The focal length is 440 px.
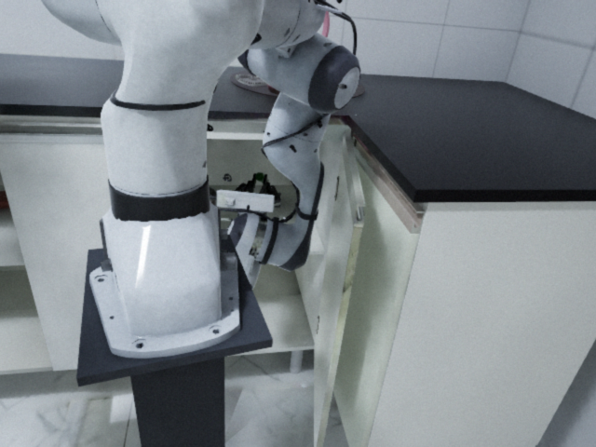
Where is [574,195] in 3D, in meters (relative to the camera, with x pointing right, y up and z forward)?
(0.452, 0.046, 0.711)

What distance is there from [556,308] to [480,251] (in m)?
0.25

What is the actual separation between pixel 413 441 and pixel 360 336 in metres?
0.28

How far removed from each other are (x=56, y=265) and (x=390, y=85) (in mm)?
1022

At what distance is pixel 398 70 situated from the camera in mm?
1448

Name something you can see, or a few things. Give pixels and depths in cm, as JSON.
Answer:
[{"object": "white cabinet door", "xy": [344, 237], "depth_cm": 83.2}]

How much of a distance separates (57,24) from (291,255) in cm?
94.0

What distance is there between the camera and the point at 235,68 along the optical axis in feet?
4.38

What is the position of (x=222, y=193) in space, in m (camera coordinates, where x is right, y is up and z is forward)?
(-0.174, 0.070, 1.021)

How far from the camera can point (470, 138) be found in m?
0.91

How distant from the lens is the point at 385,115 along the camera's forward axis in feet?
3.32

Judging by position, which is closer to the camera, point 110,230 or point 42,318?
point 110,230

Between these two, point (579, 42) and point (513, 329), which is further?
point (579, 42)

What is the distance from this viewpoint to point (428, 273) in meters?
0.76

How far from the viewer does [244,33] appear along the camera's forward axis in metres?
0.39

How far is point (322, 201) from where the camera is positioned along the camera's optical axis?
48.85 inches

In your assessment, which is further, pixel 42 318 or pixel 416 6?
pixel 416 6

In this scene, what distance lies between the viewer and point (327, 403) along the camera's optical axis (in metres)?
0.93
